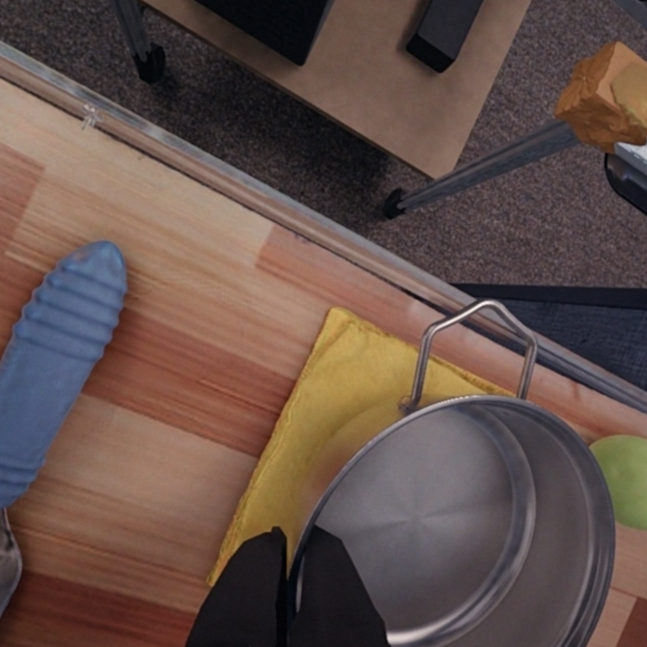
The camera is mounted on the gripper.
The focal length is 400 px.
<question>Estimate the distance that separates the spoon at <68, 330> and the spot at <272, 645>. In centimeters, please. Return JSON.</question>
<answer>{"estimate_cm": 9}</answer>
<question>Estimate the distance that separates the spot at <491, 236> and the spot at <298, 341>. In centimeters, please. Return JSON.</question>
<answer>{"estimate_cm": 71}</answer>
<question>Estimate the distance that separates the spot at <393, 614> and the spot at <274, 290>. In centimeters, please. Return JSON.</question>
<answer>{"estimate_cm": 12}</answer>
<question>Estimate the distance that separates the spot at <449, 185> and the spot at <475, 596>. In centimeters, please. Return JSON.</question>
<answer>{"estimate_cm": 44}</answer>
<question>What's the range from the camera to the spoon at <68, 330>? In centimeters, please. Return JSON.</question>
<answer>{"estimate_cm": 11}</answer>
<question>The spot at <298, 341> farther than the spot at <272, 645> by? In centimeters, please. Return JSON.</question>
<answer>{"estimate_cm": 7}</answer>
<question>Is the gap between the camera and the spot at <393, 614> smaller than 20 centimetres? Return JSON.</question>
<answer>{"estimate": true}</answer>
